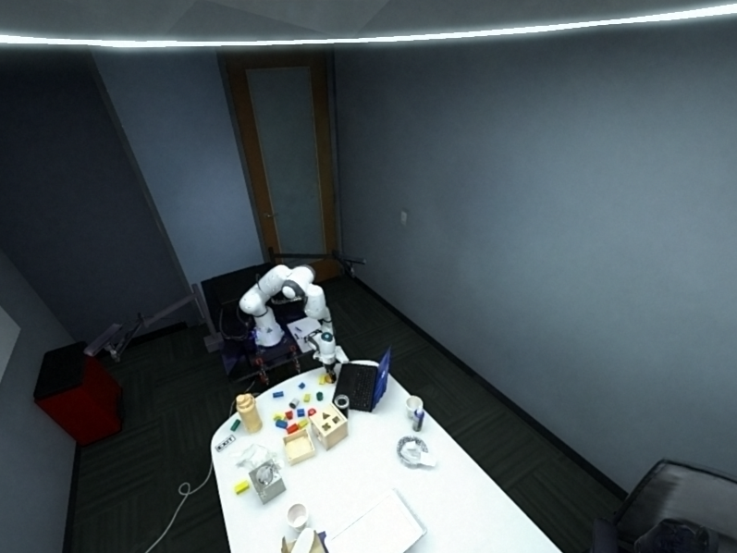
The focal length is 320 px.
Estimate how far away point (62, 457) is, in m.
2.15
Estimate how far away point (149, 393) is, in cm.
278.7
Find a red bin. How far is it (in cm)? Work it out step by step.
Location: (79, 377)
Endpoints: (45, 353), (110, 436)
Apparent size = sqrt((110 - 45)^2 + (436 - 353)^2) = 105 px
Real size ≈ 77.7 cm
Depth = focal length * real size / apparent size = 320 * 77.7 / 105 = 236.8 cm
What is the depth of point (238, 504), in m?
1.42
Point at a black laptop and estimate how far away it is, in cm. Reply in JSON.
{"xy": [365, 387], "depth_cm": 187.9}
